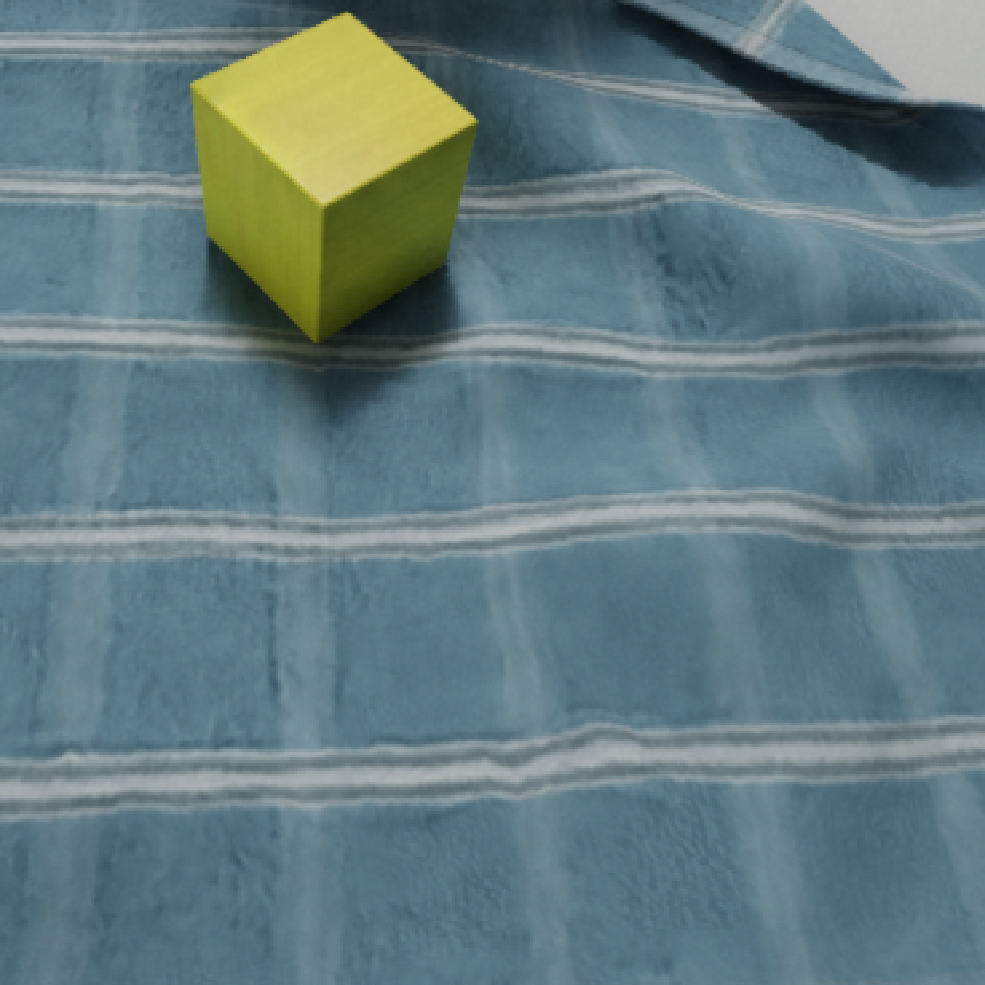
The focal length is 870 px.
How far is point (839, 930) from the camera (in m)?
0.18
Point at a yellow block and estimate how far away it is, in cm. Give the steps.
Pixel: (309, 113)
Endpoints: (230, 65), (434, 269)
Size in the image = √((434 - 230)² + (269 - 65)²) = 288 px
Real size ≈ 7.5 cm
Distance = focal length · real size / size in the image = 870 · 7.5 / 288 = 22.7 cm
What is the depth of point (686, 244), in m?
0.26
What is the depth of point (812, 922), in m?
0.18
